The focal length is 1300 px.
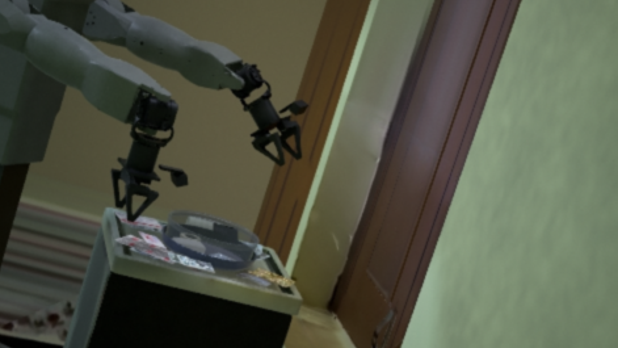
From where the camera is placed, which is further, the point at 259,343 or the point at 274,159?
the point at 274,159

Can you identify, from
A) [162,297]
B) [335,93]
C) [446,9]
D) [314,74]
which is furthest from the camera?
[314,74]

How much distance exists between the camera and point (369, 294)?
2.74m

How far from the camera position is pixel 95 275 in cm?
259.6

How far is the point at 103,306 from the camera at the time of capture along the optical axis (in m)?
2.44

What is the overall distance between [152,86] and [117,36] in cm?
61.7

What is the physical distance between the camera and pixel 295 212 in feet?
11.53

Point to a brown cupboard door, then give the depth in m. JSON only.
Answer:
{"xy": [378, 301], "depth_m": 2.675}

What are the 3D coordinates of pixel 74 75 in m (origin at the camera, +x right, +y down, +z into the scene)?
(-0.474, -0.199, 2.625)

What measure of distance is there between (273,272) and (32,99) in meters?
0.70

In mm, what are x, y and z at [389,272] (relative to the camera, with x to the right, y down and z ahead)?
(163, 200, 2648)

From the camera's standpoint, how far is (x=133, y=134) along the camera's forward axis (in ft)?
8.48

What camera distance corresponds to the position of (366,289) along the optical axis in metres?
2.76

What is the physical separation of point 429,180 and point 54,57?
31.36 inches

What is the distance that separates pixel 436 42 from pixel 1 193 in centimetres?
105.7

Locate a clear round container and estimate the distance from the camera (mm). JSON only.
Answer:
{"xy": [218, 238], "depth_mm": 2706}

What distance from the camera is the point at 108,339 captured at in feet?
8.08

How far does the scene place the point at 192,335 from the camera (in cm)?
249.6

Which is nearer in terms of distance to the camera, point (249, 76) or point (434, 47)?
point (434, 47)
